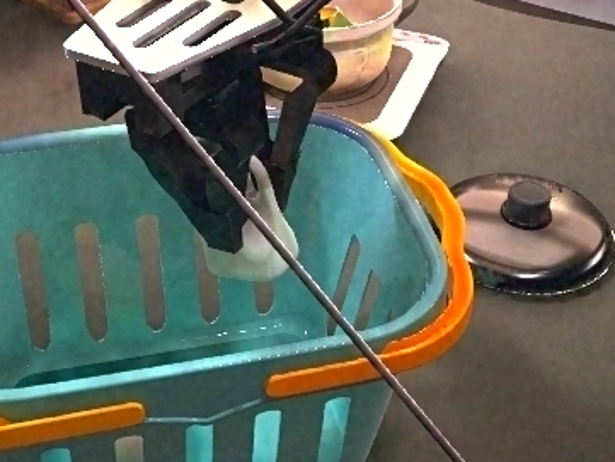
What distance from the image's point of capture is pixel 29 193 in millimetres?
560

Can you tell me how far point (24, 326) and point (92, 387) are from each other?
7.32 inches

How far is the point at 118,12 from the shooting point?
1.375ft

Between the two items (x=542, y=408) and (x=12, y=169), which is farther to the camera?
(x=542, y=408)

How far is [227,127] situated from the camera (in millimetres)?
432

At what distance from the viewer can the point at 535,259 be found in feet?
2.194

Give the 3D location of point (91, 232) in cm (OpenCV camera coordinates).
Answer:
(-13.6, 0.1, 70.1)

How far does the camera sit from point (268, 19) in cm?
41.5

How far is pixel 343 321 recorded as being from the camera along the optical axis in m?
0.210

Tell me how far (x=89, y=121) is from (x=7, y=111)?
61 mm

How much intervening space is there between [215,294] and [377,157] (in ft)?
0.513

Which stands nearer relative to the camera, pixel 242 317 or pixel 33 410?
pixel 33 410

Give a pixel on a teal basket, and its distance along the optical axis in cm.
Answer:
(31, 449), 45.5 cm

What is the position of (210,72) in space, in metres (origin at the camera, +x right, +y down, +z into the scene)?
(-0.036, -0.059, 0.415)

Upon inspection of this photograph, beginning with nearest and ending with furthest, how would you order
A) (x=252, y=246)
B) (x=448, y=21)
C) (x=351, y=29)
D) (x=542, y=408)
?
(x=252, y=246) < (x=542, y=408) < (x=351, y=29) < (x=448, y=21)

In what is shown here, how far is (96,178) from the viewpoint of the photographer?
0.566 m

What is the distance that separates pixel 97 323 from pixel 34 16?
380 millimetres

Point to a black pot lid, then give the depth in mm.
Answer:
[511,231], 686 mm

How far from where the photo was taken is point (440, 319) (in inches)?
18.29
